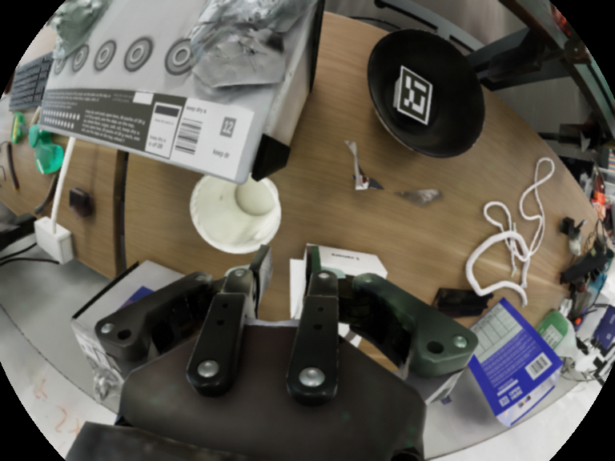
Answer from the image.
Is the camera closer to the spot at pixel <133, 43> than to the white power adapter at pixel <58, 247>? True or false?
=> True.
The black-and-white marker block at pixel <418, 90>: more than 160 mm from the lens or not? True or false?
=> True.
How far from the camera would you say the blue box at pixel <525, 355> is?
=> 250 mm.
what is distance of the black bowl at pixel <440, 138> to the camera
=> 268 mm.
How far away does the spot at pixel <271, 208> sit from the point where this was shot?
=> 314 mm.
